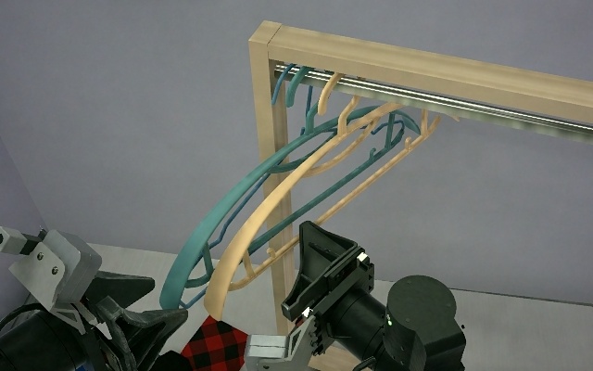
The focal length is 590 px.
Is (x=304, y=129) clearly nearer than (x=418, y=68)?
No

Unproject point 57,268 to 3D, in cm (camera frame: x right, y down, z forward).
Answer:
(-17.0, 5.9, 42.0)

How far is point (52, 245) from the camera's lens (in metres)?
0.433

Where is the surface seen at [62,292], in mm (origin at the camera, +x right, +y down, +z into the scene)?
(-166, 76, 419)

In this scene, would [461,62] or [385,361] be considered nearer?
[461,62]

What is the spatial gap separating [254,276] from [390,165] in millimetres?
219

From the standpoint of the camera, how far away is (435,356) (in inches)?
18.28

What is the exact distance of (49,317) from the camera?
1.558 feet

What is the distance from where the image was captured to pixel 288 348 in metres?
0.540

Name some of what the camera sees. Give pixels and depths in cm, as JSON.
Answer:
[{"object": "teal hanger", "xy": [191, 256], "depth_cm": 56.7}, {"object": "blue hanger", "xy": [215, 242], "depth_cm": 60.9}, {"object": "wooden clothes rack", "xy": [345, 51], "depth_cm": 51.8}, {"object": "light orange hanger", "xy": [255, 223], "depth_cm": 58.0}]

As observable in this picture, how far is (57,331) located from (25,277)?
0.062 m

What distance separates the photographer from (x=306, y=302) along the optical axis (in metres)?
0.578

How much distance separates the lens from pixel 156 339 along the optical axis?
1.729 feet

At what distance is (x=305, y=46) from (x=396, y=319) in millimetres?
247

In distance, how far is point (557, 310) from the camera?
101.3 centimetres

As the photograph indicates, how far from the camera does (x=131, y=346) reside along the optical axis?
0.518m

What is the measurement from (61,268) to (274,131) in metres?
0.262

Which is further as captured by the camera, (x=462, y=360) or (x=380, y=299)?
(x=380, y=299)
